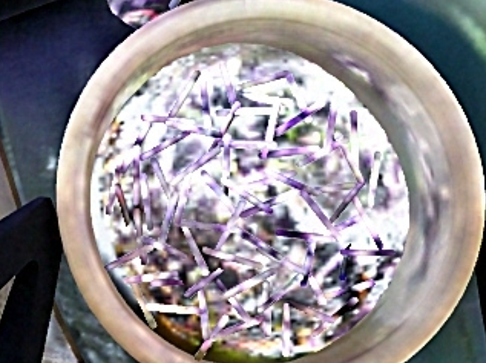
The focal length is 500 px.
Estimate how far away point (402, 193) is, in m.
0.110
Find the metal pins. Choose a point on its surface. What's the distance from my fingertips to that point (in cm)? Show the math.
Where the fingertips would meet: pixel (267, 224), depth ≈ 11.0 cm
Metal pins: pixel (147, 251), depth ≈ 10.6 cm
Forward = object depth − fingertip depth = 10.6 − 11.0 = -0.4 cm
Right of the fingertips ≈ -2.6 cm
Down from the fingertips ≈ 0.6 cm
Total distance = √(forward² + right² + down²) = √((-0.4)² + (-2.6)² + 0.6²) = 2.7 cm
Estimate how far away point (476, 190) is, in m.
0.103
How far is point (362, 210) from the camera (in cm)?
10.7
